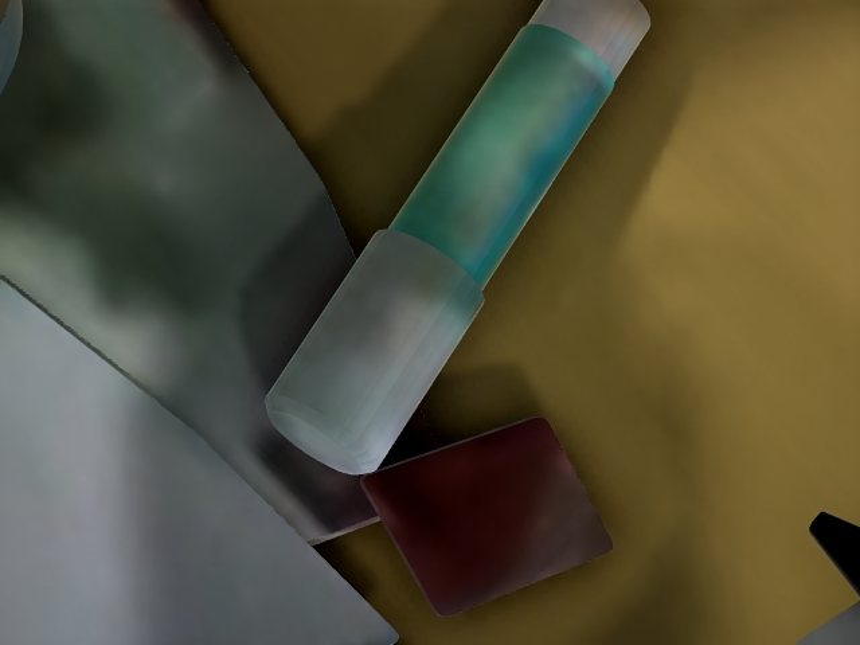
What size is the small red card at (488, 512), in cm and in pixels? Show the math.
True size ≈ 3.5 cm
Edge pixels: (397, 549), (577, 477)
Size in pixels = sqrt((577 - 397)^2 + (549 - 477)^2) = 194 px
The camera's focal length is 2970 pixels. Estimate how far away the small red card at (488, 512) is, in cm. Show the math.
Depth = focal length * true size / size in pixels = 2970 * 3.5 / 194 = 53.6 cm
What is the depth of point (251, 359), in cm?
53.1
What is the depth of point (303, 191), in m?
0.537
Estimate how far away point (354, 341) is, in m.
0.508
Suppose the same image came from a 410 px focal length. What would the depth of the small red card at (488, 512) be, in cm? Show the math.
Depth = focal length * true size / size in pixels = 410 * 3.5 / 194 = 7.4 cm
